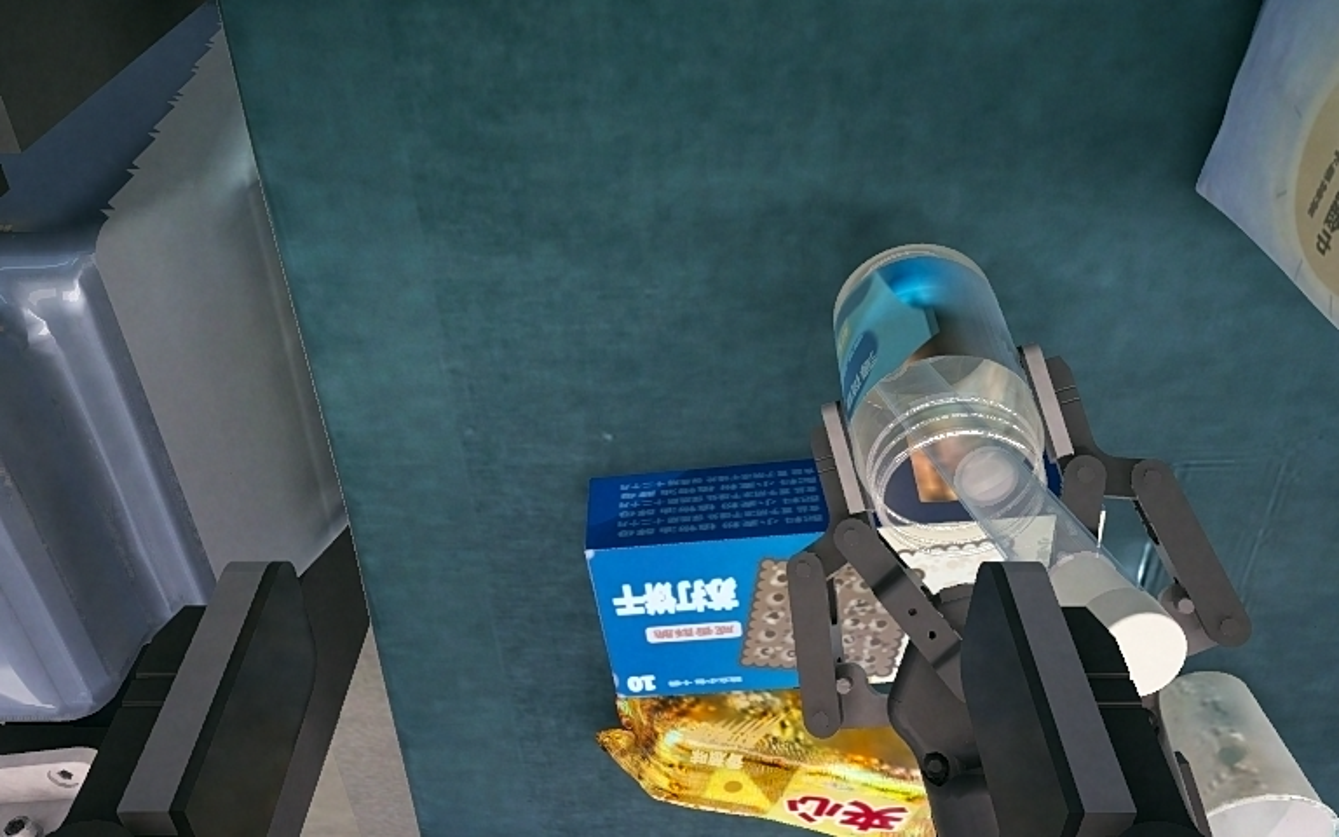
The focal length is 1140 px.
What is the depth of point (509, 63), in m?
0.41
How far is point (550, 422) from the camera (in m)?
0.50
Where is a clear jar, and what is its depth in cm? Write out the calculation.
Location: (917, 361)
Edge pixels: (849, 428), (1024, 373)
Span in the image = √((1024 − 849)² + (428 − 373)²) = 183 px
Real span ≈ 5.6 cm
Depth = focal length × real span / span in the image = 1140 × 5.6 / 183 = 34.9 cm
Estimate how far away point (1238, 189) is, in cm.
38.3
